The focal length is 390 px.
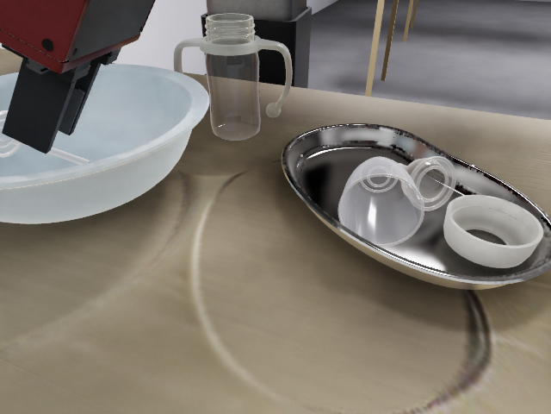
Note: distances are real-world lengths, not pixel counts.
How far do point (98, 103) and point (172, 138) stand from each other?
0.538ft

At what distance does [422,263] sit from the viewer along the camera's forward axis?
0.738 feet

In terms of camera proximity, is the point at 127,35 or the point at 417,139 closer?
the point at 127,35

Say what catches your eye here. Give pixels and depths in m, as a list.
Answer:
- white collar ring (489, 210): 0.248 m
- baby bottle (237, 117): 0.343 m
- clear bottle cap (386, 217): 0.257 m

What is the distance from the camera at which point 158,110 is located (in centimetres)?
33.3

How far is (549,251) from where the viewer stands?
0.21 meters

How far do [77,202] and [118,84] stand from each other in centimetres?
16.5

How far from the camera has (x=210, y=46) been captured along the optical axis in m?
0.31

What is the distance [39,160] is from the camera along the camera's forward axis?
1.015 feet

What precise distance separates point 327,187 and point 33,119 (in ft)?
0.66

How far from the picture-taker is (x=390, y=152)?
1.105 ft

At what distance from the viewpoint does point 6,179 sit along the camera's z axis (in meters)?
0.19

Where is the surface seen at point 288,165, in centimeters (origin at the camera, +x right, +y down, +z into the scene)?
(1.0, -3.1, 28.8)

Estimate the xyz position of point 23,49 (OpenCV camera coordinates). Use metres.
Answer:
(-0.118, -0.073, 0.182)

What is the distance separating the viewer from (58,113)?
0.25 m

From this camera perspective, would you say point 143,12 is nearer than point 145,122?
Yes

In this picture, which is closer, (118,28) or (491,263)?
(491,263)

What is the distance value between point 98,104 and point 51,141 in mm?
100
